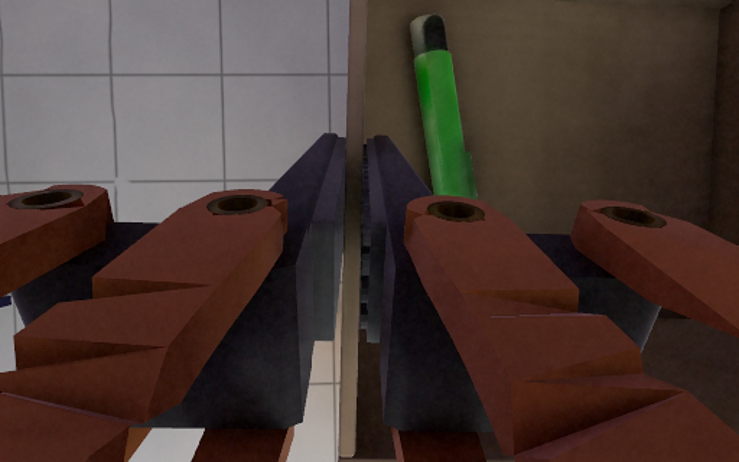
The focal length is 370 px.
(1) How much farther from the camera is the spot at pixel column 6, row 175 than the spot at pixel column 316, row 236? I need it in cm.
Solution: 114.0 cm
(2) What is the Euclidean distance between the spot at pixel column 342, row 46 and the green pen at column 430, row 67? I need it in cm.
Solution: 113.5 cm
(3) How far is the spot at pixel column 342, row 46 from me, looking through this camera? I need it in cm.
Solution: 121.0 cm
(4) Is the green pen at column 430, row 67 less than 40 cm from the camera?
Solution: yep
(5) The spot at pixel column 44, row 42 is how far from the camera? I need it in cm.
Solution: 118.0 cm
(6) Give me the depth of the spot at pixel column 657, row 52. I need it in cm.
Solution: 22.3 cm
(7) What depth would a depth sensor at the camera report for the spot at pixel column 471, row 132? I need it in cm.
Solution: 22.1 cm
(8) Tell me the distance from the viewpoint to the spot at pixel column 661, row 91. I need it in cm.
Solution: 22.4 cm
